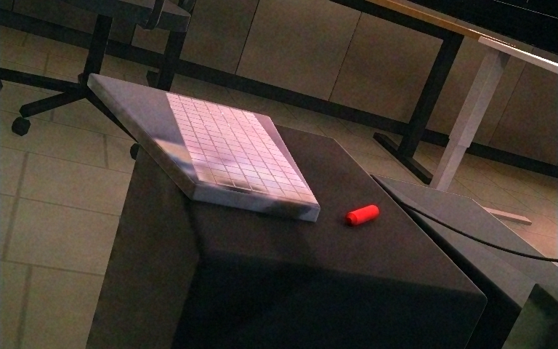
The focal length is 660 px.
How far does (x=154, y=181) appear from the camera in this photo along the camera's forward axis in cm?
83.4

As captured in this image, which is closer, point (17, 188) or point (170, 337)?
point (170, 337)

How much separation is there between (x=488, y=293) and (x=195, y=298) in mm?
340

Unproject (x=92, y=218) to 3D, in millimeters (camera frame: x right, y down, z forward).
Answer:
(-474, 112, 1670)

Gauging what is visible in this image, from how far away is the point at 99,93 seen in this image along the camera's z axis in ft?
2.838

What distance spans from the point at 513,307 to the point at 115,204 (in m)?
1.299

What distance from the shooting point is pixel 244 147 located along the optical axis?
0.806m

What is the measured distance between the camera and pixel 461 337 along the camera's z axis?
68.1 centimetres

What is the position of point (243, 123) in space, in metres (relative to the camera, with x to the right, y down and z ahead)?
(-0.049, -0.069, 0.904)

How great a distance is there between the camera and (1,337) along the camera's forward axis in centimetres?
114.6

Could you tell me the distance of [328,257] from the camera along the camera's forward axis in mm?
637

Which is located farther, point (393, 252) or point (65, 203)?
point (65, 203)

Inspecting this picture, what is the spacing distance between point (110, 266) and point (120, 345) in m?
0.236

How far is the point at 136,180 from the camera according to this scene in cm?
96.8

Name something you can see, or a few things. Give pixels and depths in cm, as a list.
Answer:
- red cylinder (368, 216): 74.9 cm

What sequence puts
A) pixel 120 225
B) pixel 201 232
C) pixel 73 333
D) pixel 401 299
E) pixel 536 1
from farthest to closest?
pixel 73 333
pixel 120 225
pixel 401 299
pixel 201 232
pixel 536 1

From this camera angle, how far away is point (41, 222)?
156.1 cm

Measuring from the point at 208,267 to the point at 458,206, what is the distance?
53.9 cm
